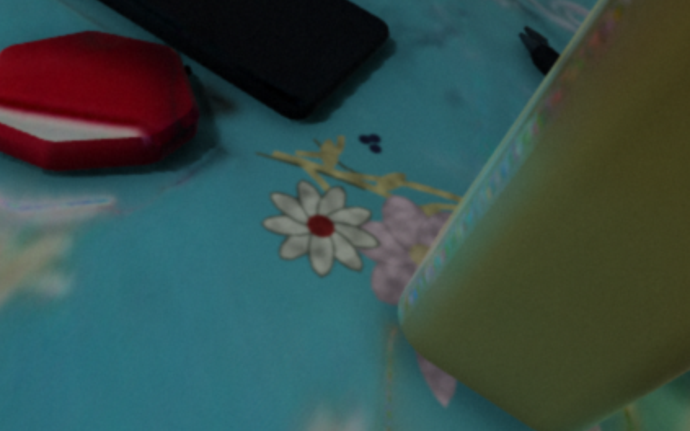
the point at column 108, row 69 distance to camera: 22.3 centimetres
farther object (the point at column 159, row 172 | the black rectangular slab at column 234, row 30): the black rectangular slab at column 234, row 30
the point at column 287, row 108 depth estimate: 24.9 centimetres
